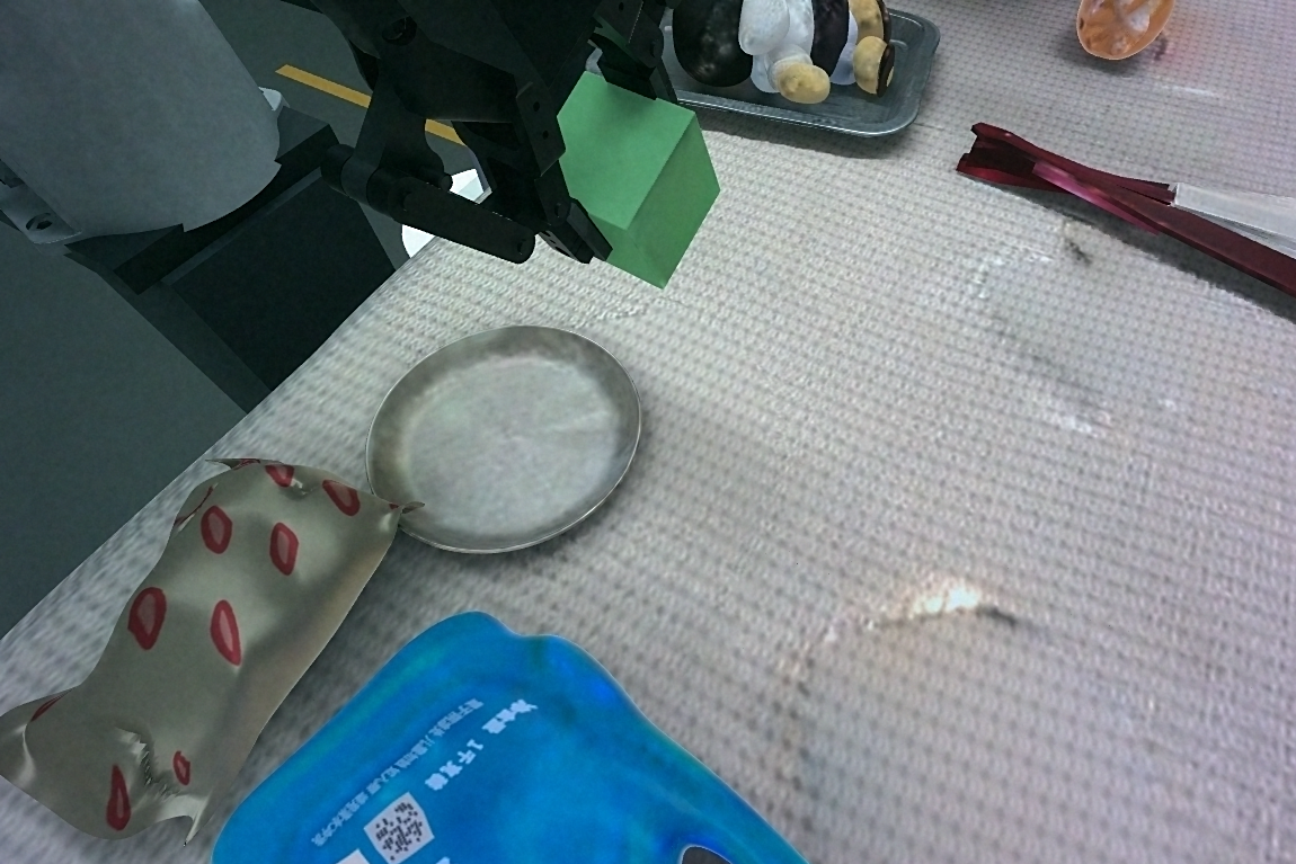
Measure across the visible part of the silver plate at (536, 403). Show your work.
Actual size ≈ 14.0 cm
Opposite edges: (368, 483), (637, 394)
Size in pixels = √((637 - 368)² + (483 - 394)²) = 283 px
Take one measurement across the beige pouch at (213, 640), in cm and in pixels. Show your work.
Actual size ≈ 6.7 cm
Opposite edges: (136, 588), (289, 692)
Size in pixels = √((289 - 136)² + (692 - 588)²) = 185 px
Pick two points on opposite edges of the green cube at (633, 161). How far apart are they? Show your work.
Actual size ≈ 5.2 cm
Opposite edges: (600, 230), (664, 100)
Size in pixels = √((664 - 600)² + (230 - 100)²) = 145 px
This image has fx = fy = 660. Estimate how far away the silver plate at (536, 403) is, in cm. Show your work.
Depth = focal length · actual size / size in pixels = 660 · 14.0 / 283 = 32.7 cm
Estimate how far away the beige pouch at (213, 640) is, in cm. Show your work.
Depth = focal length · actual size / size in pixels = 660 · 6.7 / 185 = 23.9 cm
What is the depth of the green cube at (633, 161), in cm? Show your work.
Depth = focal length · actual size / size in pixels = 660 · 5.2 / 145 = 23.7 cm
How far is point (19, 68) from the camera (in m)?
0.339
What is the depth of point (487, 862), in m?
0.190
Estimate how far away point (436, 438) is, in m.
0.349
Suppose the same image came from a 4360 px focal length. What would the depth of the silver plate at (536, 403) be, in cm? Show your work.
Depth = focal length · actual size / size in pixels = 4360 · 14.0 / 283 = 215.7 cm
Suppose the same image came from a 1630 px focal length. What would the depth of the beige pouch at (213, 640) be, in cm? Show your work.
Depth = focal length · actual size / size in pixels = 1630 · 6.7 / 185 = 59.0 cm
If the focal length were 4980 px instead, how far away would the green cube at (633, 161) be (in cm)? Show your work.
Depth = focal length · actual size / size in pixels = 4980 · 5.2 / 145 = 178.6 cm
